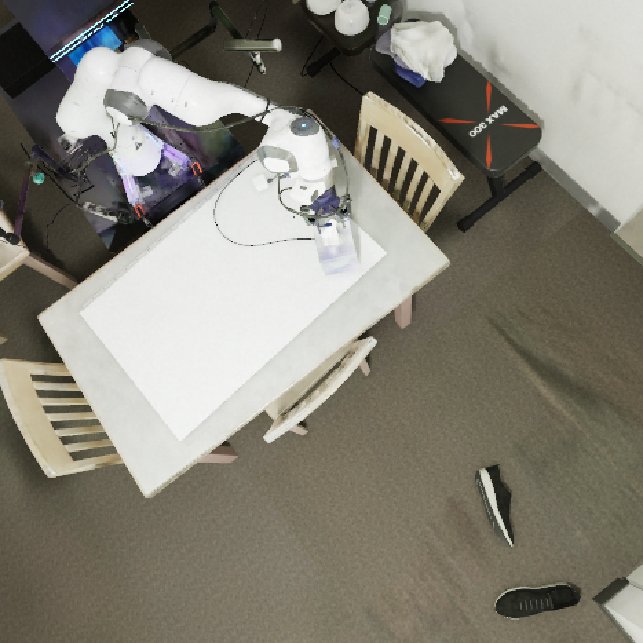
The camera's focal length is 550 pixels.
**Tell me how far it is between the white board at [258, 302] and the shoe at [514, 607].**
1.52 m.

**Say the depth of the white board at [258, 302].**
1.79 m.

**Give me the range from the camera to the wooden chair at [417, 143].**
1.73 m.

